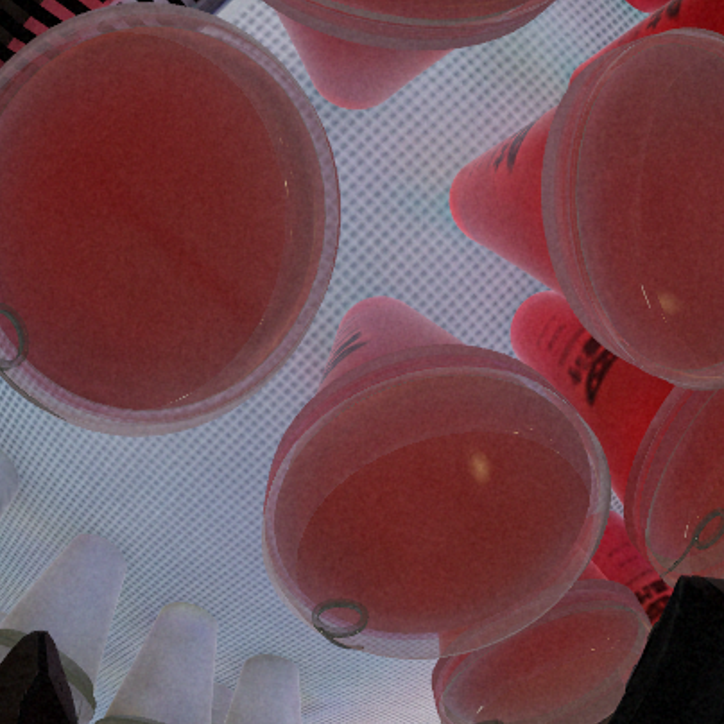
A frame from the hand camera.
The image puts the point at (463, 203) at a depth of 8.7 inches.
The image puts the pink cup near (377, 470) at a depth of 3.6 inches.
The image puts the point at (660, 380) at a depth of 5.3 inches.
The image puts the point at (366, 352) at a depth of 5.7 inches.
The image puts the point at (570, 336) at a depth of 8.1 inches.
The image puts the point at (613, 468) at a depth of 5.9 inches.
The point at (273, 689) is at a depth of 13.3 inches.
